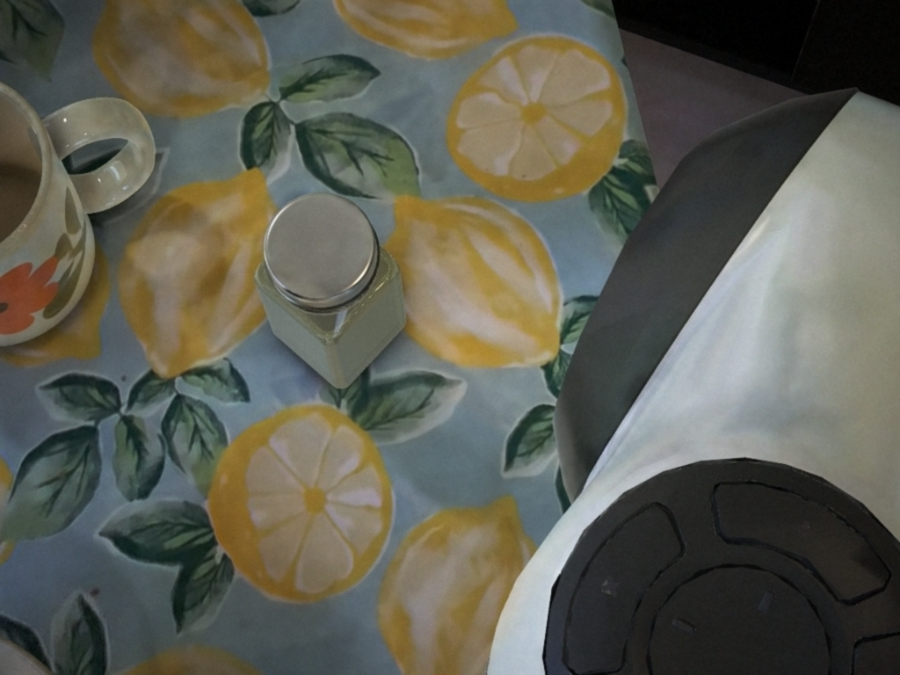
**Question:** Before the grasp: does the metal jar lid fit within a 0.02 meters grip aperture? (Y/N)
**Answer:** N

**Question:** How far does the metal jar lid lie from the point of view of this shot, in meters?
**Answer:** 0.732

